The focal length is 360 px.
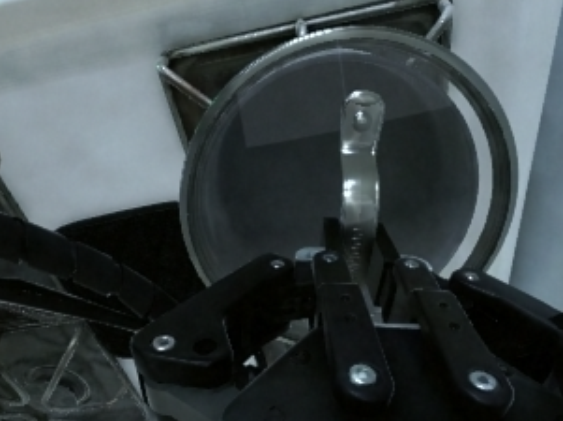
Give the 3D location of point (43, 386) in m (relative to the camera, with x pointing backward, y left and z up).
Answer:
(-0.427, 0.305, -0.232)

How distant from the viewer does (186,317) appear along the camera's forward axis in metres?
0.09

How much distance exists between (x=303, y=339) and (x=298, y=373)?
12 millimetres

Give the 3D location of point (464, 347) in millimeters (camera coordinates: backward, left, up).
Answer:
(-78, -43, -33)

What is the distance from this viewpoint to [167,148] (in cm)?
33.6

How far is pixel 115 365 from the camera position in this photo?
420 millimetres

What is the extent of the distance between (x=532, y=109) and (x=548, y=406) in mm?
298

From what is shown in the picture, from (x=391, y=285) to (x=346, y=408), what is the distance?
0.07m

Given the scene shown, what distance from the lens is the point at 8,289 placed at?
106 mm

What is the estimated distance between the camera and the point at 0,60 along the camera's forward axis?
30.5cm

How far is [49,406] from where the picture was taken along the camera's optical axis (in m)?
0.41

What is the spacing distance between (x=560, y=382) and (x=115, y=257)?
1.220 ft

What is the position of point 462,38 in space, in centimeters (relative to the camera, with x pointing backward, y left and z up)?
(-30.6, -13.6, 11.7)

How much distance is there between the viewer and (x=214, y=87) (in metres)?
0.34

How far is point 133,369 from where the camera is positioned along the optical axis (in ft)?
1.42

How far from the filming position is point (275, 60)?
16.4cm

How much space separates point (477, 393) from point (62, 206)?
382mm
